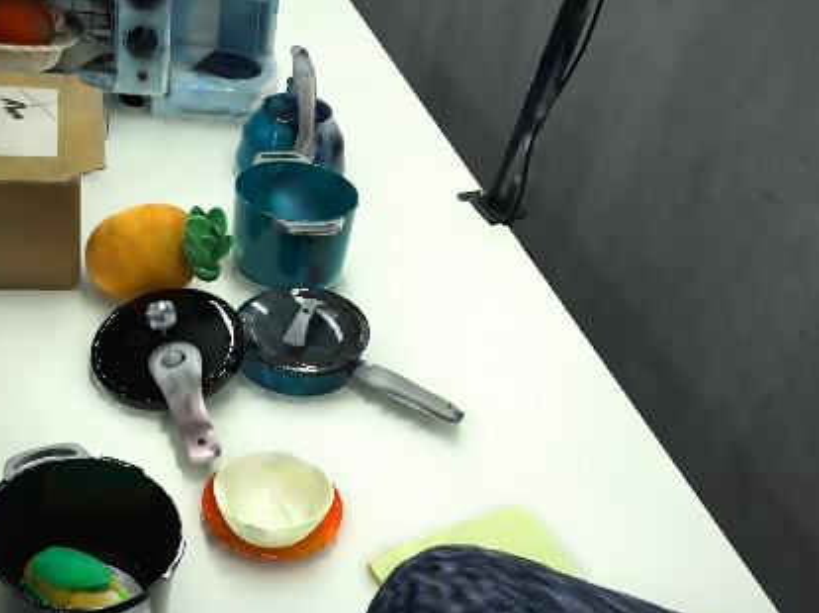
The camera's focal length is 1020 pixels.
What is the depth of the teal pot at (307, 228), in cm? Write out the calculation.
Real span ~ 11.0 cm
Edges: (231, 217), (353, 226)
Span in pixels = sqrt((353 - 231)**2 + (226 - 217)**2) = 122 px
Depth = focal length * real span / span in pixels = 1020 * 11.0 / 122 = 92.0 cm
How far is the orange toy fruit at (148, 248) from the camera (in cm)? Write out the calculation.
Real span ~ 12.7 cm
Edges: (85, 263), (227, 231)
Span in pixels = sqrt((227 - 85)**2 + (263 - 231)**2) = 146 px
Depth = focal length * real span / span in pixels = 1020 * 12.7 / 146 = 88.7 cm
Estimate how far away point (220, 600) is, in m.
0.66
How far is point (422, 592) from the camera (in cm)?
46.7
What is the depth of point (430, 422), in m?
0.84
